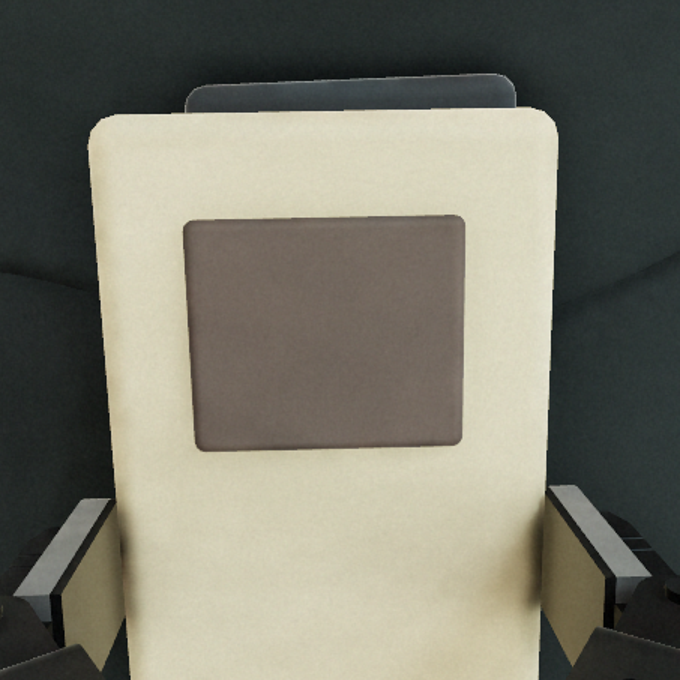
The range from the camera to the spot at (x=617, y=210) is 18.2 cm.
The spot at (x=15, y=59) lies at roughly 17.5 cm from the camera.
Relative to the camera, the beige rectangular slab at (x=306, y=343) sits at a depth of 13.1 cm.
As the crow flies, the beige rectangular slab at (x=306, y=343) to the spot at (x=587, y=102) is 9.3 cm.
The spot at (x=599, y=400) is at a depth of 18.9 cm.
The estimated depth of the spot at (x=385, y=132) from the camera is 12.5 cm.
